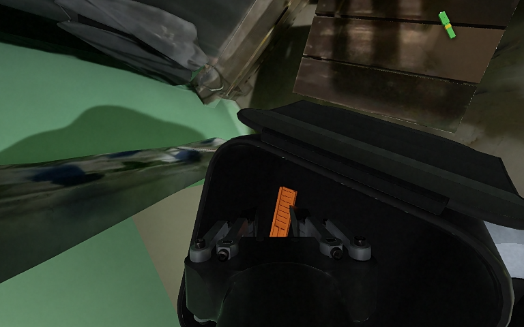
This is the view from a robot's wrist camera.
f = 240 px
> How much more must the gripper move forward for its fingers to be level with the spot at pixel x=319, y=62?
Close to 35.6 centimetres.
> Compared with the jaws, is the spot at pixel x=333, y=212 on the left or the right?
That's right.
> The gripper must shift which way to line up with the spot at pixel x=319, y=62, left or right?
For the spot at pixel x=319, y=62, it's right.
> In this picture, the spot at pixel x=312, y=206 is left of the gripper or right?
The answer is right.
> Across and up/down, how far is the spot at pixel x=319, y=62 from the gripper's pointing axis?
Move the gripper 11.3 centimetres right and 23.6 centimetres up.
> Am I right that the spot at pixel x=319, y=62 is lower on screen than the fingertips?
No.
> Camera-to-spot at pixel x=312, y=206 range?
I'd estimate 24.9 centimetres.
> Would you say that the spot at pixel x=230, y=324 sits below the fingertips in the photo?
Yes.
